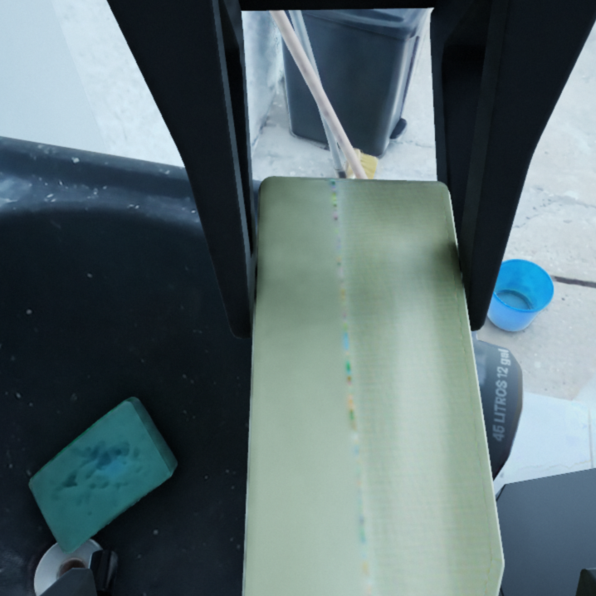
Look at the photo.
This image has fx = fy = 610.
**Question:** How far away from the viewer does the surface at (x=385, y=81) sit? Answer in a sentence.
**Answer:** Along the camera's viewing axis, the surface at (x=385, y=81) is 1574 mm out.

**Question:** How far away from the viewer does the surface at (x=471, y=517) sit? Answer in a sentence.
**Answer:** Along the camera's viewing axis, the surface at (x=471, y=517) is 84 mm out.

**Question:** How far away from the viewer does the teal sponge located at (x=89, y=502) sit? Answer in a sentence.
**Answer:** Along the camera's viewing axis, the teal sponge located at (x=89, y=502) is 532 mm out.

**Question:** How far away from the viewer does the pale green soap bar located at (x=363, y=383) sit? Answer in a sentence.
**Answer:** Along the camera's viewing axis, the pale green soap bar located at (x=363, y=383) is 97 mm out.

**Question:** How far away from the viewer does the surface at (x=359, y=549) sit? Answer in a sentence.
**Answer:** Along the camera's viewing axis, the surface at (x=359, y=549) is 83 mm out.

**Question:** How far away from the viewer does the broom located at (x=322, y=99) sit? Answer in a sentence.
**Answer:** Along the camera's viewing axis, the broom located at (x=322, y=99) is 1221 mm out.

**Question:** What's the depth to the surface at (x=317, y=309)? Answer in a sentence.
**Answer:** The surface at (x=317, y=309) appears at a camera distance of 106 mm.

